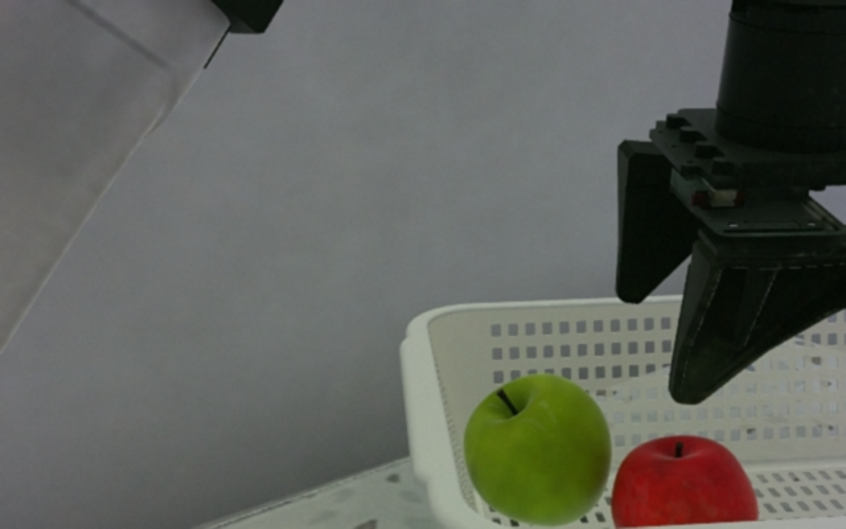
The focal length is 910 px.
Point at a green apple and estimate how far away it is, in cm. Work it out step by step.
Location: (561, 456)
Edges: (464, 450), (612, 450)
Apparent size = 612 − 464 = 148 px
Actual size ≈ 7.8 cm
Depth = focal length × actual size / apparent size = 910 × 7.8 / 148 = 48.0 cm
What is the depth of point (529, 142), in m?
0.67
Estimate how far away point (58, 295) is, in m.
0.50
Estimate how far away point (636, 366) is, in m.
0.79
